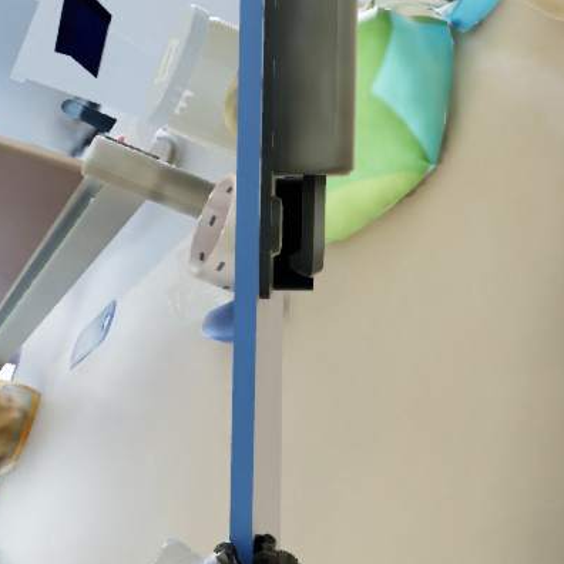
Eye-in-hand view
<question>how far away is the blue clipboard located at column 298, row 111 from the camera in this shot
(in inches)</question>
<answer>~3.5 in</answer>
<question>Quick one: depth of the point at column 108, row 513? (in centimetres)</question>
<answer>~90.3 cm</answer>
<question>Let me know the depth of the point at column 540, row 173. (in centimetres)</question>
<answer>~42.6 cm</answer>
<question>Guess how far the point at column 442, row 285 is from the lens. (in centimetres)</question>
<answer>~47.3 cm</answer>
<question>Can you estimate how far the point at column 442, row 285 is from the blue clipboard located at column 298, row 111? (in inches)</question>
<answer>~15.5 in</answer>
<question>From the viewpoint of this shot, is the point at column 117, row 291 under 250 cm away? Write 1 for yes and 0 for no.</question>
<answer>1</answer>
